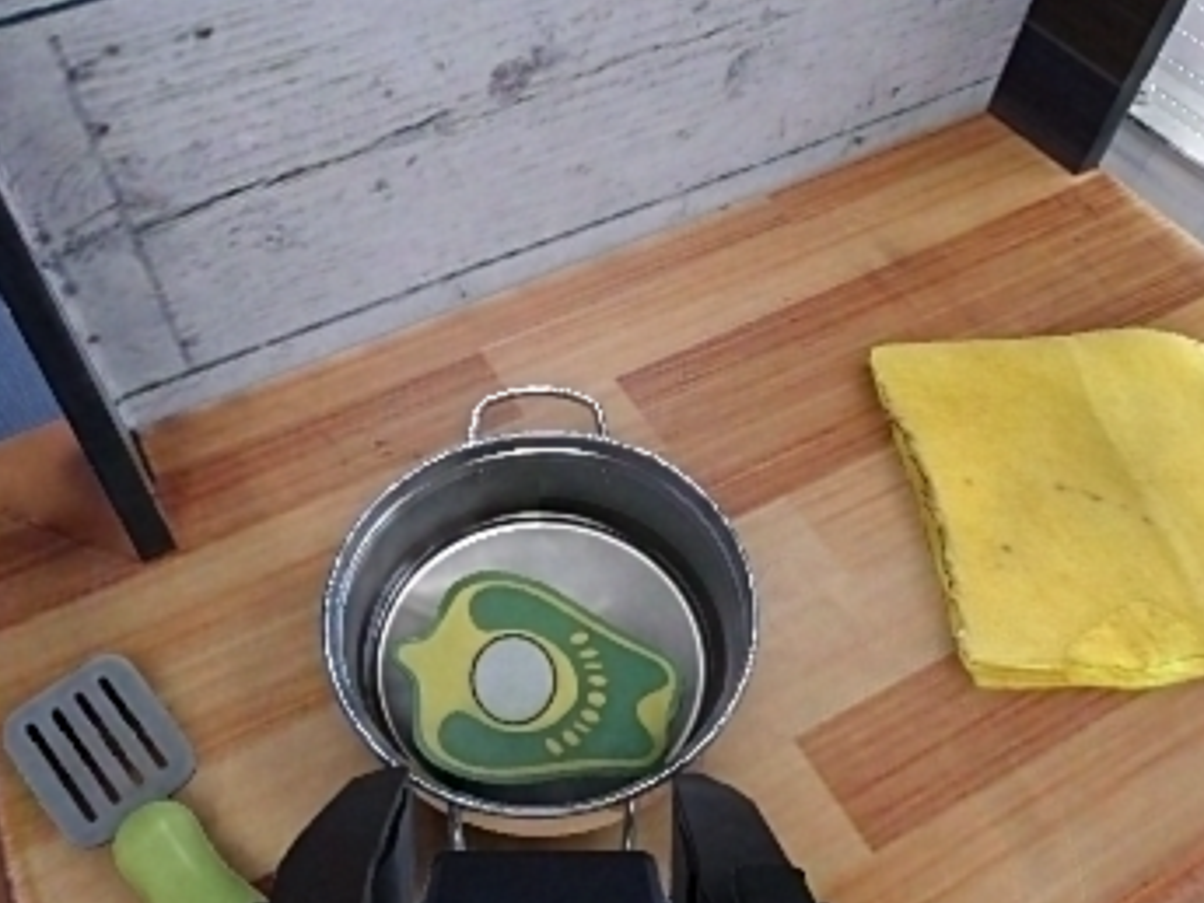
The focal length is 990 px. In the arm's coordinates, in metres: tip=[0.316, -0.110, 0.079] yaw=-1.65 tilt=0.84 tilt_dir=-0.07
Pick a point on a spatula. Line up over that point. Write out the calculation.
Spatula: at (166, 827)
Where the gripper would land: (541, 873)
Gap right in the image ≈ -0.082 m
Gap up in the image ≈ 0.007 m
Image right, in the arm's axes = (cos(yaw), sin(yaw)) = (cos(-1.65), sin(-1.65)) = (-0.079, -0.997)
Image up, in the arm's axes = (-sin(yaw), cos(yaw)) = (0.997, -0.079)
Move = gap right × image right + gap up × image up = -0.082 × (-0.079, -0.997) + 0.007 × (0.997, -0.079) = (0.013, 0.081) m
Goal = tip + move = (0.316, -0.110) + (0.013, 0.081) = (0.329, -0.029) m
Distance to move = √(0.013² + 0.081²) = 0.082 m
Lined up to begin with (within 0.02 m)? 0.082 ≥ 0.02, so no
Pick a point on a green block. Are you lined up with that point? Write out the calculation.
Green block: at (516, 680)
Where the gripper would land: (541, 873)
Gap right in the image ≈ -0.006 m
Gap up in the image ≈ 0.038 m
Image right, in the arm's axes = (cos(yaw), sin(yaw)) = (cos(-1.65), sin(-1.65)) = (-0.079, -0.997)
Image up, in the arm's axes = (-sin(yaw), cos(yaw)) = (0.997, -0.079)
Move = gap right × image right + gap up × image up = -0.006 × (-0.079, -0.997) + 0.038 × (0.997, -0.079) = (0.038, 0.003) m
Goal = tip + move = (0.316, -0.110) + (0.038, 0.003) = (0.354, -0.107) m
Distance to move = √(0.038² + 0.003²) = 0.038 m
Lined up (within 0.02 m)? 0.038 ≥ 0.02, so no
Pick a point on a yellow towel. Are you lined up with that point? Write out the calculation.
Yellow towel: at (1083, 558)
Where the gripper would land: (541, 873)
Gap right in the image ≈ 0.143 m
Gap up in the image ≈ 0.079 m
Image right, in the arm's axes = (cos(yaw), sin(yaw)) = (cos(-1.65), sin(-1.65)) = (-0.079, -0.997)
Image up, in the arm's axes = (-sin(yaw), cos(yaw)) = (0.997, -0.079)
Move = gap right × image right + gap up × image up = 0.143 × (-0.079, -0.997) + 0.079 × (0.997, -0.079) = (0.067, -0.149) m
Goal = tip + move = (0.316, -0.110) + (0.067, -0.149) = (0.383, -0.259) m
Distance to move = √(0.067² + (-0.149)²) = 0.163 m
Lined up (within 0.02 m)? 0.163 ≥ 0.02, so no
